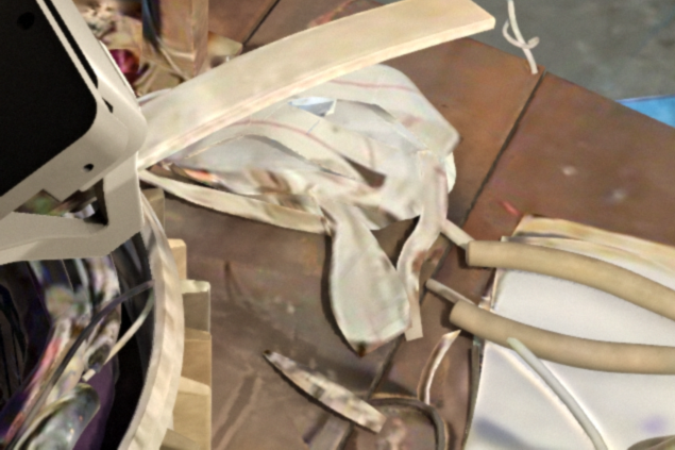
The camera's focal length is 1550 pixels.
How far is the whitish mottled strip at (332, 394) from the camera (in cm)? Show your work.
True size ≈ 6.4 cm
Opposite edges: (262, 352), (382, 424)
Size in the image = sqrt((382 - 262)^2 + (424 - 352)^2) = 140 px
Distance = focal length * true size / size in the image = 1550 * 6.4 / 140 = 70.9 cm
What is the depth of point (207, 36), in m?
0.816
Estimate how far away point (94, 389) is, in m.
0.502
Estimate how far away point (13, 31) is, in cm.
30.5
